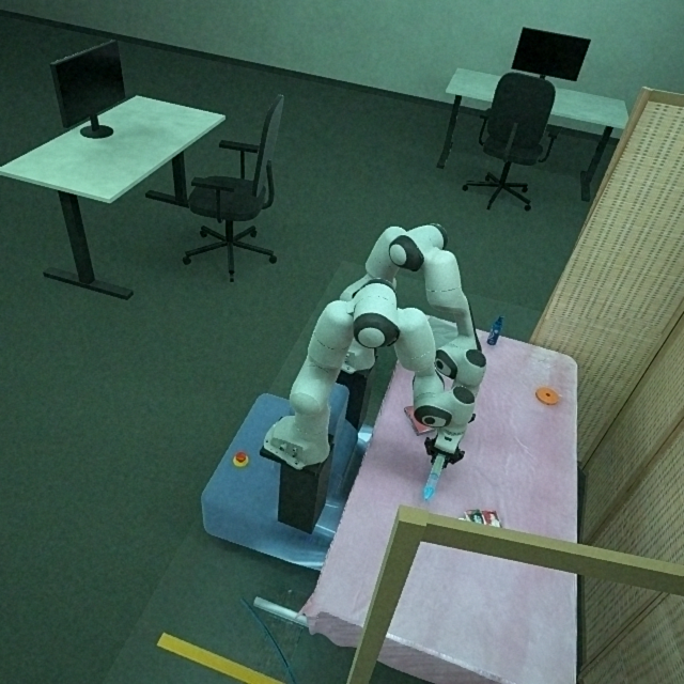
**Question:** Is the spot at pixel (319, 456) located more distant from the camera compared to the spot at pixel (315, 398)?
**Answer:** yep

**Question:** Which of these is closer to the viewer: the spot at pixel (370, 267) or the spot at pixel (451, 402)? Reply in plain English.
**Answer:** The spot at pixel (451, 402) is the nearer one.

**Question:** the depth at the spot at pixel (376, 292)? Reply in plain English.
**Answer:** I'd say 1.48 m.

**Question:** How far is the spot at pixel (398, 351) from where the picture was taken? Reply in plain English.
**Answer:** Approximately 1.54 m.

**Question:** The spot at pixel (451, 402) from the spot at pixel (370, 267), distance? Reply in plain English.
**Answer:** The distance is about 0.56 m.

**Question:** In this image, is the spot at pixel (345, 350) over 0.8 m away from the camera?
**Answer:** yep

**Question:** What's the straight distance from the spot at pixel (398, 351) over to the spot at pixel (376, 292)? Reply in plain English.
**Answer:** I get 0.17 m.

